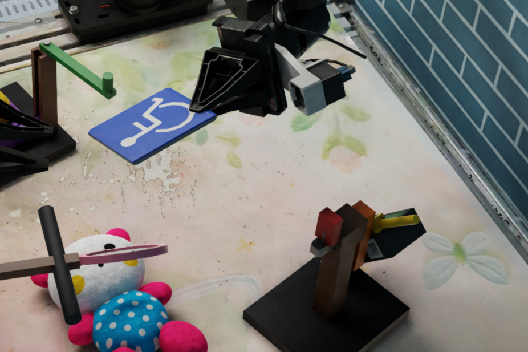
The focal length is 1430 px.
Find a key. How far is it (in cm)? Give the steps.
Position in the image: (331, 224)
Edge pixels: (317, 224), (340, 229)
Apparent size = √((340 − 317)² + (229 − 224)²) = 24 px
Real size ≈ 2.5 cm
Distance from the camera = focal length × real size / apparent size = 1430 × 2.5 / 24 = 149.0 cm
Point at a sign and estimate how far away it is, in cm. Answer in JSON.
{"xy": [149, 121], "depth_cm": 139.1}
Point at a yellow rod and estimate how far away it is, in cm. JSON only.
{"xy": [399, 221], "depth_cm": 145.2}
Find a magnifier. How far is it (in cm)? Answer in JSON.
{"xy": [56, 259], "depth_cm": 142.0}
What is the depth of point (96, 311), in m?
1.499
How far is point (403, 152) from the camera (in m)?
1.754
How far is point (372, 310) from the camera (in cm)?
155.9
